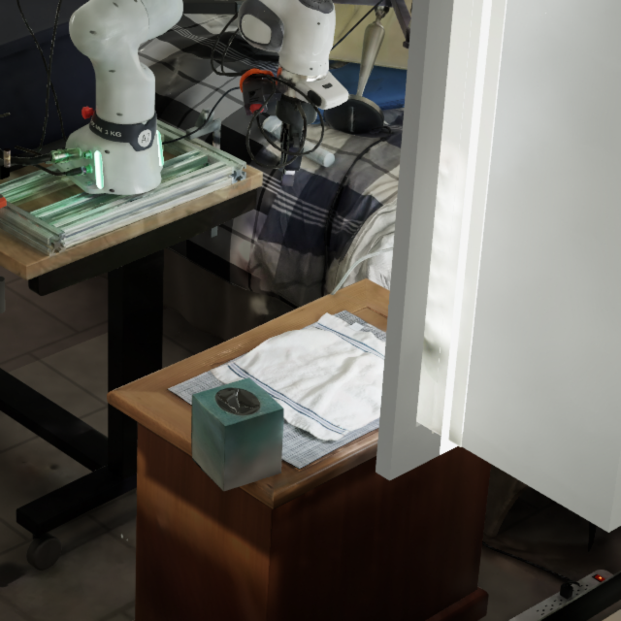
Operator: Which one's nearer, the tissue box located at [241, 408] or the surface at [134, 461]?
A) the surface at [134, 461]
B) the tissue box located at [241, 408]
Robot: B) the tissue box located at [241, 408]
Operator: The grey woven placemat located at [298, 446] is it farther from camera than the black power cord located at [567, 589]?
A) No
B) Yes
Robot: A) No
Operator: camera to the surface at [427, 568] distance pls
A) 1766 centimetres
B) 838 centimetres
C) 398 centimetres
Robot: C) 398 centimetres
Operator: camera to the surface at [54, 52] distance pls
A) 782 centimetres
B) 425 centimetres
Robot: B) 425 centimetres
Operator: Give me the depth of the surface at [246, 275].
A) 469 centimetres
B) 670 centimetres
Robot: A) 469 centimetres
